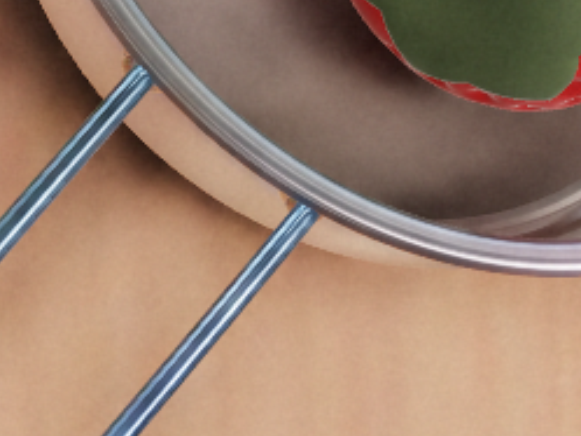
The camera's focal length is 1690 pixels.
Question: Distance of point [465, 183] relative to point [85, 292] in centimetres?
Answer: 4

Question: From where this photo was taken, how far away is point [313, 40] in centimetres?
Answer: 17

Question: please estimate depth for point [45, 17]
Use centimetres.
Answer: 17

Question: how far away is point [411, 322] from the camera in this shot
Use centimetres.
Answer: 17

